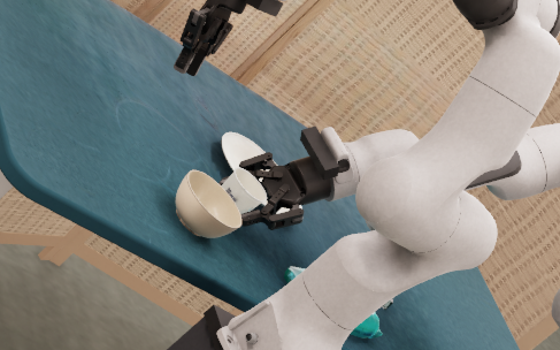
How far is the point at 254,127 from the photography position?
3222 millimetres

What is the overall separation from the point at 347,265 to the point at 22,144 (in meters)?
0.49

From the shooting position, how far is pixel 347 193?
2.83 metres

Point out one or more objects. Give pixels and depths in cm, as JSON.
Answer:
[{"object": "beige bowl", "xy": [200, 205], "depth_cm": 262.9}, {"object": "paper cup", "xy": [239, 192], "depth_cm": 274.1}]

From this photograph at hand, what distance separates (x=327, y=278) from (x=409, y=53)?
4.643ft

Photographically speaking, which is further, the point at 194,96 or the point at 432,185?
the point at 194,96

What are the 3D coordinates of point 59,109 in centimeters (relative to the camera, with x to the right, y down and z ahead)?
(-33.5, -9.9, 261.6)

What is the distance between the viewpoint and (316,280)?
2433 millimetres

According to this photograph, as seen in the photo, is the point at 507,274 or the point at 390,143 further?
the point at 507,274

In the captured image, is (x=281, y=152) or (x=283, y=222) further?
(x=281, y=152)

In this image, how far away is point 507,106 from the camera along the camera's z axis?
2.35 metres

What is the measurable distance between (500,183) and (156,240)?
2.013ft

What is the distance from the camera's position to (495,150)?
2360 mm

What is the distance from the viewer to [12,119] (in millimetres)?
2473

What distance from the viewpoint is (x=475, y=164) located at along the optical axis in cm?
235.2

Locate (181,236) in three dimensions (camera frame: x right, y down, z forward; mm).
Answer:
(-151, 94, 2638)

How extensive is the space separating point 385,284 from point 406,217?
13.8 centimetres

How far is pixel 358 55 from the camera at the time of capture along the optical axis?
12.266 feet
